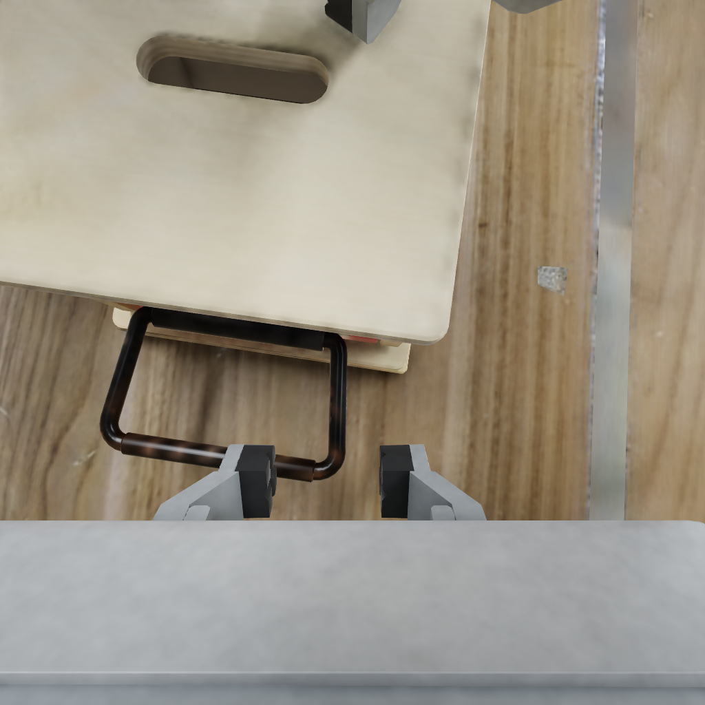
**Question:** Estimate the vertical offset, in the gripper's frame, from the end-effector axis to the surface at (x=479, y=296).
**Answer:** 24 mm up.

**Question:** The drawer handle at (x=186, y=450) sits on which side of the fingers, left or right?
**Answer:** Left.

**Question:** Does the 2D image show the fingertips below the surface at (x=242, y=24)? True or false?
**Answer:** True.

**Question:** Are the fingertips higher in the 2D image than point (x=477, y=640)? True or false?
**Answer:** True.

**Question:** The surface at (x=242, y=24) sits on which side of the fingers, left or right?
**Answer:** Left.

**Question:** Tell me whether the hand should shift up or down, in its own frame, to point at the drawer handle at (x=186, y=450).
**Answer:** Down.

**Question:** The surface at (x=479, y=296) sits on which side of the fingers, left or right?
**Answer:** Right.

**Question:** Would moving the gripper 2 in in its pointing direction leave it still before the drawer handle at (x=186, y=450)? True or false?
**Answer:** False.

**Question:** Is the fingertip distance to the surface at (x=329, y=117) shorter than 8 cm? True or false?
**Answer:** False.

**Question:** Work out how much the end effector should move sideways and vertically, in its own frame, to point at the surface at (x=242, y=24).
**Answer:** 25 mm left; 134 mm up.

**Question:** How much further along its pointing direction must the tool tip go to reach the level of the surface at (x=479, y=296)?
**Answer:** 119 mm.

